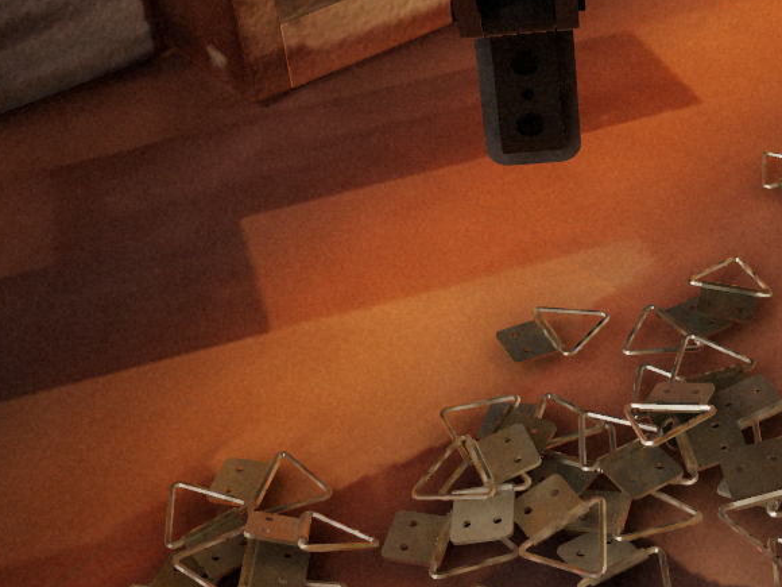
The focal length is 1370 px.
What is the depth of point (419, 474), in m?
0.33
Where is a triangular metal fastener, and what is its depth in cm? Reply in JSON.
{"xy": [545, 340], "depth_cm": 36.1}
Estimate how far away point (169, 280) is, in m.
0.42
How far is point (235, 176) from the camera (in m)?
0.46
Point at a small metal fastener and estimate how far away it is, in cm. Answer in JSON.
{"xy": [268, 532], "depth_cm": 30.5}
